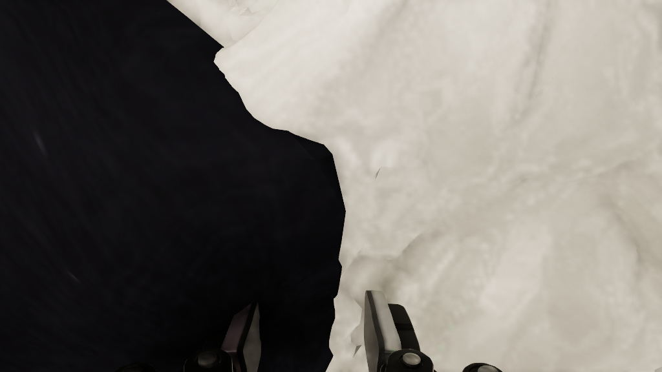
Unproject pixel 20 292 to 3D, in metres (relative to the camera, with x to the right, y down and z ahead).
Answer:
(-0.082, 0.028, 0.118)

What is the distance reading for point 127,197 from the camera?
4.39 inches

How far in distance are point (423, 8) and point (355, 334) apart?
0.504ft

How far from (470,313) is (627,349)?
7.8 centimetres

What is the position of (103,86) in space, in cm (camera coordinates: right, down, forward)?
(-6.0, -2.6, 11.7)

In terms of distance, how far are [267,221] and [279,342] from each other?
59 mm

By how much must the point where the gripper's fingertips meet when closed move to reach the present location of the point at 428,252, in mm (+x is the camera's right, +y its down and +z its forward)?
(49, -16, 31)

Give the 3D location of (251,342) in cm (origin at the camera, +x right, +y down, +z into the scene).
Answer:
(-2.4, 4.8, 13.7)

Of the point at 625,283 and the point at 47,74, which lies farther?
the point at 625,283

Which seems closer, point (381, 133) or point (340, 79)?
point (340, 79)

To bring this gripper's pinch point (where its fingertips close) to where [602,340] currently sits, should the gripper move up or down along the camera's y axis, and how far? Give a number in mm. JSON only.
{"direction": "down", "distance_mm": 25}

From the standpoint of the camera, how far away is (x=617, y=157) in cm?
15.3

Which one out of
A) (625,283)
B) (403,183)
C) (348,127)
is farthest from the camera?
(625,283)

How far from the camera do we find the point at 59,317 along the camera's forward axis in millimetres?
120

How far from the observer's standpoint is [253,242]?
12.7 cm

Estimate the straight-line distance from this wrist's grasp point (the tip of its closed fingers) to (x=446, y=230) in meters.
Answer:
0.067

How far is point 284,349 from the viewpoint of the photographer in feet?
0.529

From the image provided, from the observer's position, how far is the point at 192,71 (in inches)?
4.85

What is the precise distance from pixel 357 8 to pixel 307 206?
2.11 inches

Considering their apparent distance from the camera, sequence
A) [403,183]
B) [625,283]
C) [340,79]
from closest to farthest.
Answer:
[340,79] → [403,183] → [625,283]

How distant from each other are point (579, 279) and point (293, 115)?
15.6 centimetres

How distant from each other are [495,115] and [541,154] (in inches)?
1.17

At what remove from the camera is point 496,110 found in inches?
5.09

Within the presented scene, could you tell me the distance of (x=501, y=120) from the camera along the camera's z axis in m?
0.132

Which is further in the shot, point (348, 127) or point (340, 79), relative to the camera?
point (348, 127)

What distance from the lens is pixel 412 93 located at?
126 millimetres

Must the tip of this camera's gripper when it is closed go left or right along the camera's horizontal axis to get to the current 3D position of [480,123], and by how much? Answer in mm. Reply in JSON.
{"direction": "right", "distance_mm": 51}
